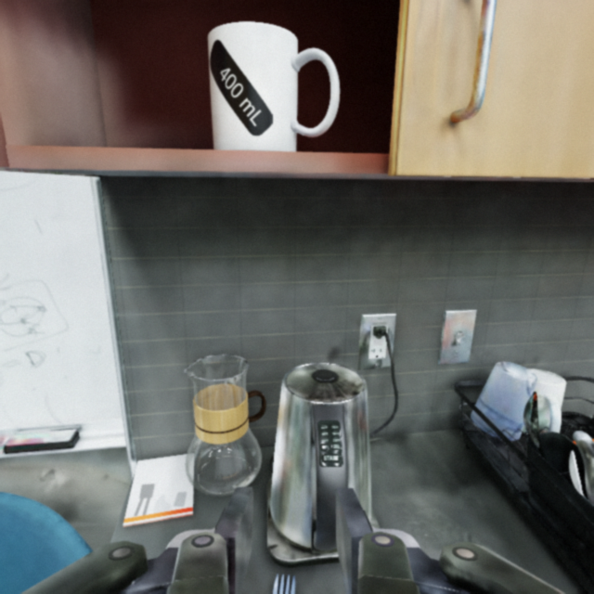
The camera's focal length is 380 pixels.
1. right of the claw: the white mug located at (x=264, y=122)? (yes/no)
No.
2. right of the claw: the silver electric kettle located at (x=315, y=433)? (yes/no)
Yes.
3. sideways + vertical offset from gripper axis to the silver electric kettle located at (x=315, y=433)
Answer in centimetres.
The gripper should go 2.2cm to the right and 4.5cm down.
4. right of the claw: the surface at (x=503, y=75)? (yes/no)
Yes.
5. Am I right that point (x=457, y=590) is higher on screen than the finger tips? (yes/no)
No.
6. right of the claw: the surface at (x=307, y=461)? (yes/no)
Yes.
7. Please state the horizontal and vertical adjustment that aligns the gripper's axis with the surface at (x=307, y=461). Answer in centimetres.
The sideways and vertical offset from the gripper's axis to the surface at (x=307, y=461) is 1.5cm to the right and 9.2cm down.
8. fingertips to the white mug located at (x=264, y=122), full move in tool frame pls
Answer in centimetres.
Using the gripper's own axes, the move from the fingertips to the white mug located at (x=264, y=122) is 2.9cm to the left, 26.4cm up and 18.5cm forward.
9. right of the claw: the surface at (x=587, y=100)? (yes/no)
Yes.
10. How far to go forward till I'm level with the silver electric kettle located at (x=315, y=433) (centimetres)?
Close to 31.6cm.
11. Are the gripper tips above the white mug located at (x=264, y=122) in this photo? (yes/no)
No.
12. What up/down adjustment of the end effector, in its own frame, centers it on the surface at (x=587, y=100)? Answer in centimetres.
The up/down move of the end effector in its own frame that lines it up with the surface at (x=587, y=100) is 28.7cm up.
